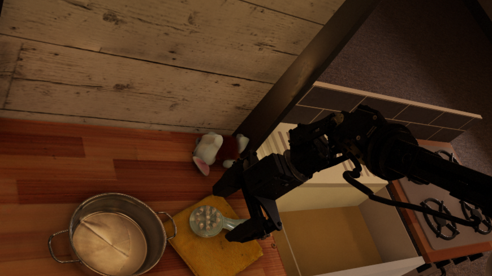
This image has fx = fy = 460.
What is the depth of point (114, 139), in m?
0.56
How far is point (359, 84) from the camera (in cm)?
216.3
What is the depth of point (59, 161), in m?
0.51
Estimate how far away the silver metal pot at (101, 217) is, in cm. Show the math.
Physical size ≈ 9.7 cm
Edge pixels: (70, 217), (159, 260)
Size in pixels = √((159 - 70)² + (260 - 217)²) = 99 px
Depth = focal length · physical size / size in pixels = 460 · 9.7 / 99 = 45.1 cm
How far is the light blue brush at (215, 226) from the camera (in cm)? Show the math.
Physical size ≈ 3.2 cm
Edge pixels: (212, 237), (220, 212)
Size in pixels = √((220 - 212)² + (237 - 212)²) = 26 px
Depth = focal length · physical size / size in pixels = 460 · 3.2 / 26 = 56.6 cm
